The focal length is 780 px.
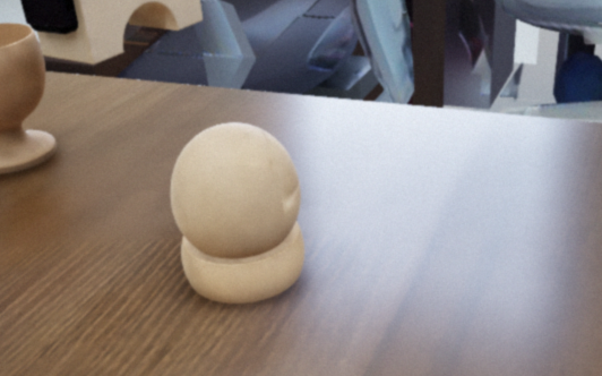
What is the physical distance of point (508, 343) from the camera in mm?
231

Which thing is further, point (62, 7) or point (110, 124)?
point (110, 124)

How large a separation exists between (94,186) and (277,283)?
122 mm

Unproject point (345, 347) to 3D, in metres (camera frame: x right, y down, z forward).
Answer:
(0.014, 0.048, 0.235)

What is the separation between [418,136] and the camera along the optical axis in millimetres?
362

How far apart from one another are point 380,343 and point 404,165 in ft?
0.389

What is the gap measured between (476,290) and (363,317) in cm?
4.0

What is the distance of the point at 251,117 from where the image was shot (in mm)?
396

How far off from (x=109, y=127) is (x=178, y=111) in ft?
0.120

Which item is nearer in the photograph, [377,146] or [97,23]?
[97,23]

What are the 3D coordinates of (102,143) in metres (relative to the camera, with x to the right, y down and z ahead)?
(-0.097, -0.022, 0.380)

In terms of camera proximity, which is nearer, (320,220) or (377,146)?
(320,220)

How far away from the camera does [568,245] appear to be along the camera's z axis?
0.275m

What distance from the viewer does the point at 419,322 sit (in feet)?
0.796

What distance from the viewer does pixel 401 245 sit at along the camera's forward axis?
0.926 ft

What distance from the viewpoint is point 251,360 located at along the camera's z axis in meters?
0.232

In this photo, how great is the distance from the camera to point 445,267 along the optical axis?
0.268 m
